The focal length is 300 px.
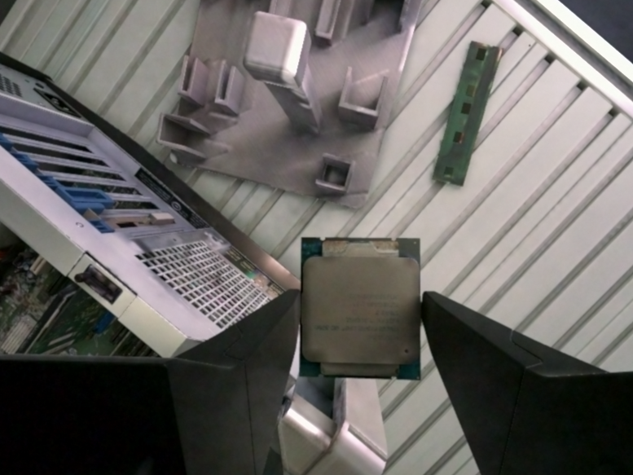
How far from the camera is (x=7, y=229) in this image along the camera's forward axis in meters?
0.292

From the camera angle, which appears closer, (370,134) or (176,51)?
(370,134)

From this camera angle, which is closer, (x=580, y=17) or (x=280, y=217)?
(x=280, y=217)

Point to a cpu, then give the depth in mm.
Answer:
(375,338), 107 mm

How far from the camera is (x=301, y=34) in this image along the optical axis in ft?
0.499

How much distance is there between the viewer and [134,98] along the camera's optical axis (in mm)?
317

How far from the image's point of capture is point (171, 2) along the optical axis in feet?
0.999

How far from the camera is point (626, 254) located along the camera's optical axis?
27.9cm

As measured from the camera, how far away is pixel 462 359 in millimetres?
78

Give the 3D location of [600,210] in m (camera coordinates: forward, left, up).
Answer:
(0.278, -0.277, 0.026)

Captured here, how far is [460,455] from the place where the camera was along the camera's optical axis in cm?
31.4

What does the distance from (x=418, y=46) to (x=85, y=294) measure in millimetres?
372

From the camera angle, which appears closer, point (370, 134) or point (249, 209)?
point (370, 134)

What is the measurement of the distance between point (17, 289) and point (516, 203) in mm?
521

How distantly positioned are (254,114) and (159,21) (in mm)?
140

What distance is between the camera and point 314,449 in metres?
0.150

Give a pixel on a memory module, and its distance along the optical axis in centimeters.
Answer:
(463, 107), 28.1 centimeters

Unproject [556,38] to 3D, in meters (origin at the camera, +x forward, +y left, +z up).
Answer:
(0.269, -0.226, 0.187)

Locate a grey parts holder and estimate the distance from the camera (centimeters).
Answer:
(322, 59), 28.6 centimeters

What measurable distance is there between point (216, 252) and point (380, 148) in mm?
182
